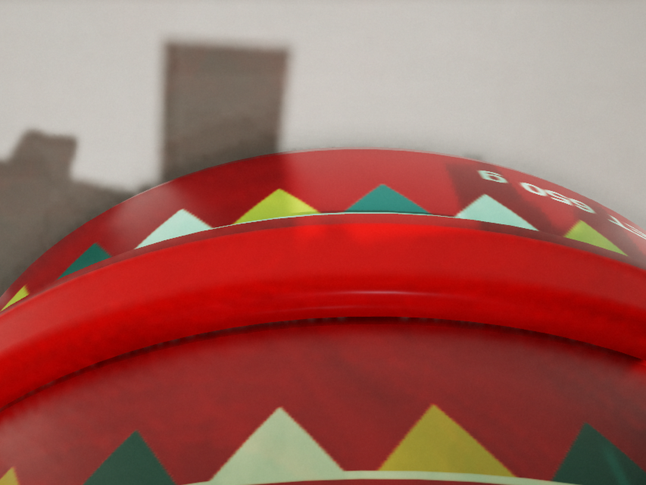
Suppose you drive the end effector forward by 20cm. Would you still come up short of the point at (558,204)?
no

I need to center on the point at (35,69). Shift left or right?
left

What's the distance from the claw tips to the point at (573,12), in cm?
10.7cm

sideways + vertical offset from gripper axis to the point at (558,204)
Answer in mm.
54mm to the right, 20mm down

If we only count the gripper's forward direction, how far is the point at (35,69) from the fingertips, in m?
0.093m

